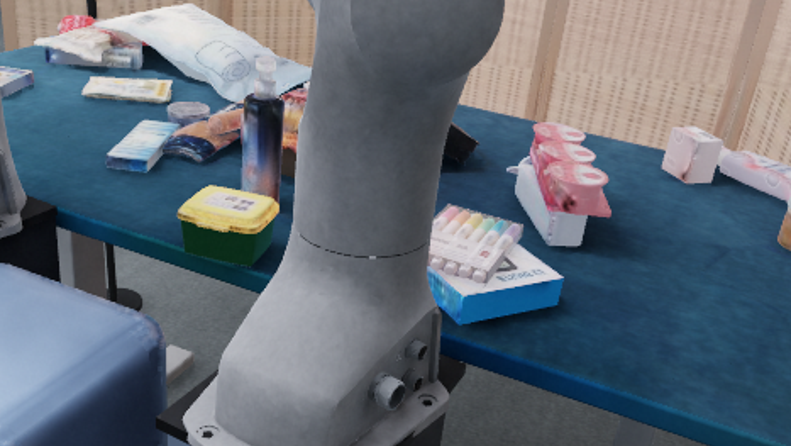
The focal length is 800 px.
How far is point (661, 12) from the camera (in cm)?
187.4
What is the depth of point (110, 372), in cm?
63.5
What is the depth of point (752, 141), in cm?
183.4
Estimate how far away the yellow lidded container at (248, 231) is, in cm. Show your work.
Physical size ≈ 10.0 cm
Edges: (178, 215), (272, 234)
Size in pixels = sqrt((272 - 178)^2 + (234 - 215)^2) = 96 px
Distance from the camera = focal length * physical size / size in pixels = 800 * 10.0 / 96 = 83.3 cm
